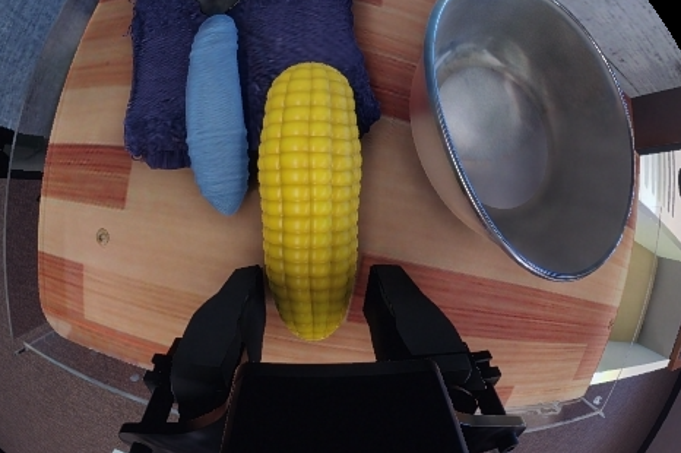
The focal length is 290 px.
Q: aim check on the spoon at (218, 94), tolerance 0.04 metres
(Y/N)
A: N
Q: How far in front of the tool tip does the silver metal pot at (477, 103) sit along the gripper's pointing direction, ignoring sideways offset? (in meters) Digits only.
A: 0.039
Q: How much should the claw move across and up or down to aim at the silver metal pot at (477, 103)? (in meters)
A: right by 0.072 and up by 0.076
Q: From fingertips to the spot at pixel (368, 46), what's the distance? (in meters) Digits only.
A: 0.109
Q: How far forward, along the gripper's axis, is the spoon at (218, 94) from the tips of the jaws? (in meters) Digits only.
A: 0.014
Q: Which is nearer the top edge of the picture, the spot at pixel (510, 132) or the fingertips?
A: the spot at pixel (510, 132)
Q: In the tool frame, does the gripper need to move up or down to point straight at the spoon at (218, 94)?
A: up
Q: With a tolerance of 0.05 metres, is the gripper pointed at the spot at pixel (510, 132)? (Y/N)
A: N
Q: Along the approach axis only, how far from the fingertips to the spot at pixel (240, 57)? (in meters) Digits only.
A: 0.031
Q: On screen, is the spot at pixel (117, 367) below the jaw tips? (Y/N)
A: Y
